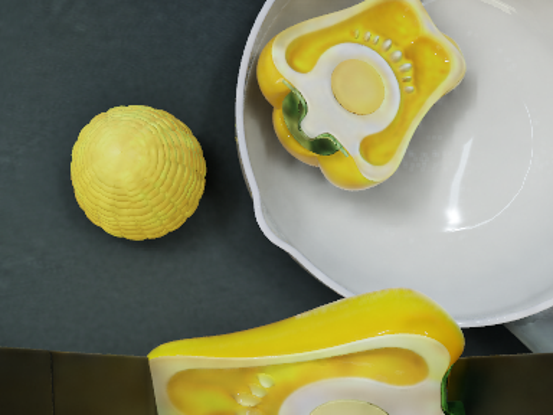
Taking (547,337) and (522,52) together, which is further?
(522,52)

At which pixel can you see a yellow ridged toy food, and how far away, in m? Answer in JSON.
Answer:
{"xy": [130, 147], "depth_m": 0.183}

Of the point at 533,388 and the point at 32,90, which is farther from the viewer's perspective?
the point at 32,90

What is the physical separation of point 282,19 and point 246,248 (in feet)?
0.224

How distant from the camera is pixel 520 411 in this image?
4.12 inches

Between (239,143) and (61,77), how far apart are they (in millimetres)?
69

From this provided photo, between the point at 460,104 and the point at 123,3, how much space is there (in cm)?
10.9

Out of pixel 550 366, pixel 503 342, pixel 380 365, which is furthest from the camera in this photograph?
pixel 503 342

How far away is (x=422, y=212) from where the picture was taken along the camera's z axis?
220 millimetres

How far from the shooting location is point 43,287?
0.709 feet

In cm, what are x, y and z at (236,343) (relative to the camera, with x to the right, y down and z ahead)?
(-0.7, 2.3, 12.5)

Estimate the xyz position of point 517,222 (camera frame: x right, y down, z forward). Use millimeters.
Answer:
(73, 5, 221)

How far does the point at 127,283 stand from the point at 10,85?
0.070 metres

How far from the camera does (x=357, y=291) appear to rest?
0.203 m

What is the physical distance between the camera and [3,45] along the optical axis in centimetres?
22.4

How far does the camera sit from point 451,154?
0.223 metres

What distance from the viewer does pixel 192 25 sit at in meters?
0.227

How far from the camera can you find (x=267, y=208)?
0.205m
